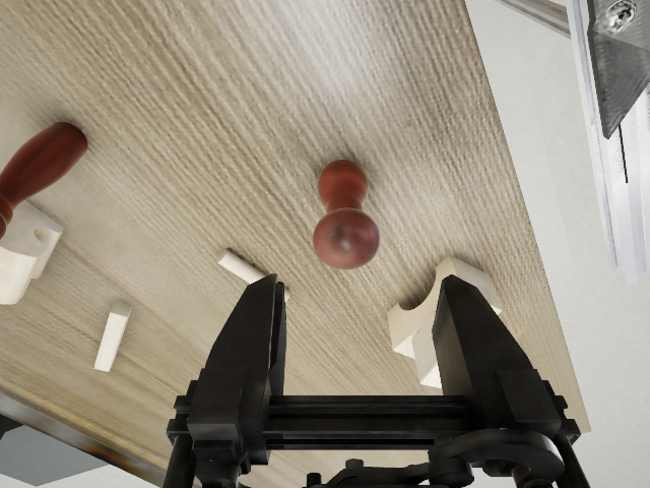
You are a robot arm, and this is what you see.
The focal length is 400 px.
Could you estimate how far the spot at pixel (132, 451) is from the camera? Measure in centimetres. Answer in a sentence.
The estimated depth of the spot at pixel (132, 451) from the camera is 39.6 centimetres.

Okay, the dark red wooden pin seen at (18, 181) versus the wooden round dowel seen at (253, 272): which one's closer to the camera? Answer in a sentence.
Between the dark red wooden pin seen at (18, 181) and the wooden round dowel seen at (253, 272), the lens is nearest to the dark red wooden pin.

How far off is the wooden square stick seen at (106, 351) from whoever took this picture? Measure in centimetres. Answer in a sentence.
Seen from the camera, the wooden square stick seen at (106, 351) lies at a depth of 27.3 centimetres.

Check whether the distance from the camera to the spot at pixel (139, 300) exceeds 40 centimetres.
No.

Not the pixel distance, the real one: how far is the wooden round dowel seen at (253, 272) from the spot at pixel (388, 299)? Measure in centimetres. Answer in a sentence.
The segment joining the wooden round dowel seen at (253, 272) and the spot at pixel (388, 299) has a length of 8.7 centimetres.

